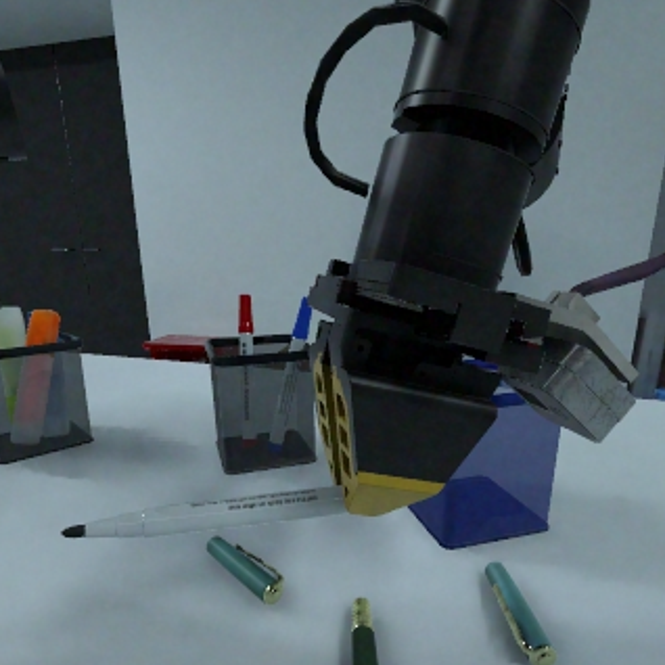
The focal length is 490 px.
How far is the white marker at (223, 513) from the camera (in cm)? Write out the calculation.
True size ≈ 10.7 cm
Edges: (61, 533), (342, 499)
Size in the image = sqrt((342 - 61)^2 + (533 - 499)^2) = 283 px
Depth = focal length * true size / size in the image = 490 * 10.7 / 283 = 18.5 cm
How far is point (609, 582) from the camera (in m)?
0.27
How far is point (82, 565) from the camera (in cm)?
28.5
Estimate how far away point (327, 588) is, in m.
0.27
